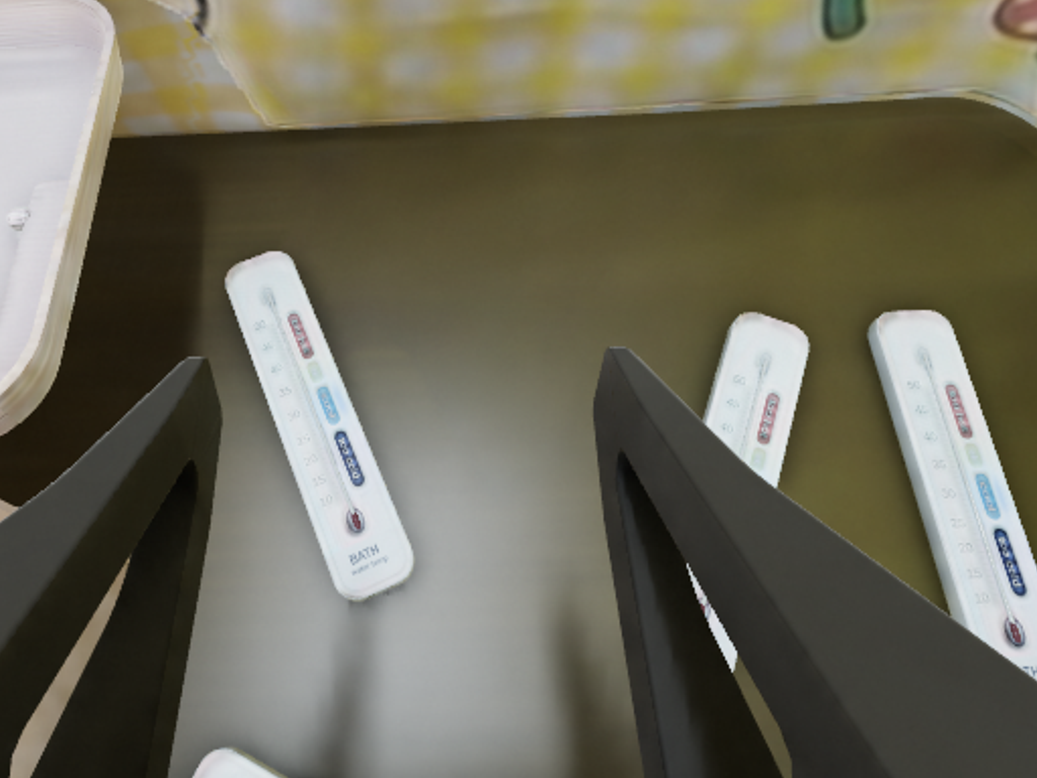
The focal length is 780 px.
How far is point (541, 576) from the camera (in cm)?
28.0
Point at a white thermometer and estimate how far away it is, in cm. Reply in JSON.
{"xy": [952, 509], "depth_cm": 27.7}
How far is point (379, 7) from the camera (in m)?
0.284
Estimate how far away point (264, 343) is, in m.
0.311
